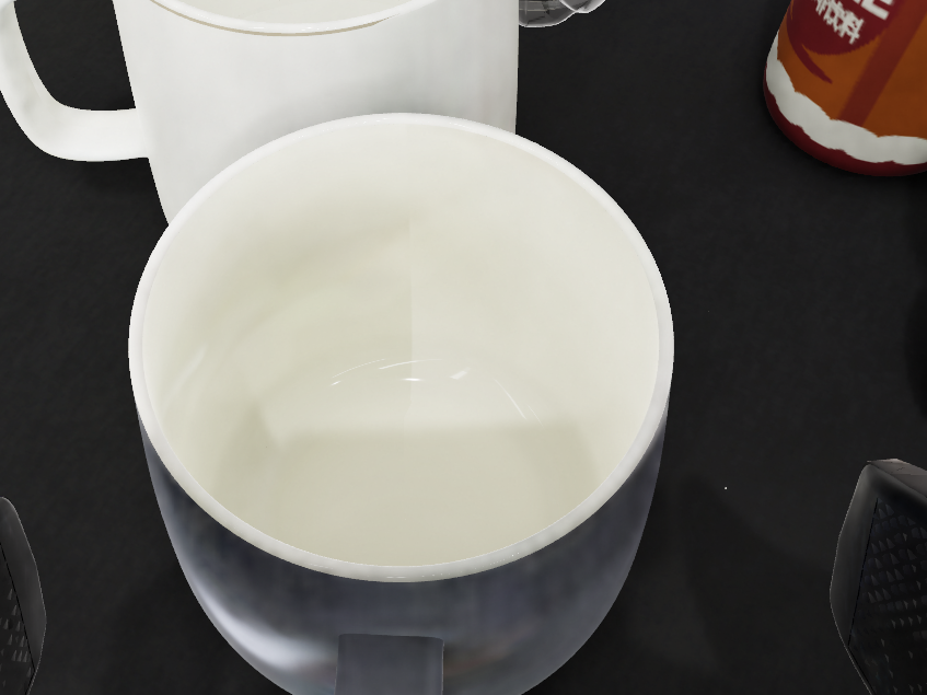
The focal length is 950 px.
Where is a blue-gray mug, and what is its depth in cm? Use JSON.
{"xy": [433, 410], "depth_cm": 22.4}
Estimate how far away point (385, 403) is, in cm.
22.6
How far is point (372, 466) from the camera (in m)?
0.218
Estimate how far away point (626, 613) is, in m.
0.206
